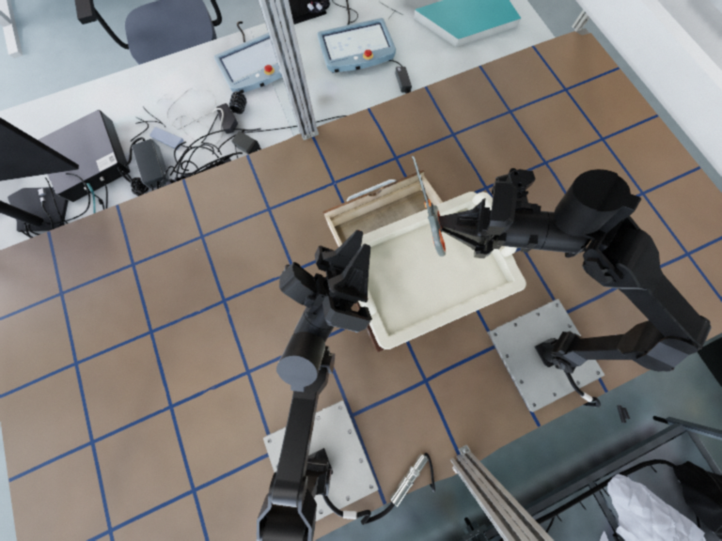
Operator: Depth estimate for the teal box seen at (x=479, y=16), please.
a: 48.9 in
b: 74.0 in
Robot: a
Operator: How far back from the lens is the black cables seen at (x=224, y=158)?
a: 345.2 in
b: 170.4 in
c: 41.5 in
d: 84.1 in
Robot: c
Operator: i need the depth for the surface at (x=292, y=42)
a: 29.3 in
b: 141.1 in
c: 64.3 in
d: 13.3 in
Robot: a
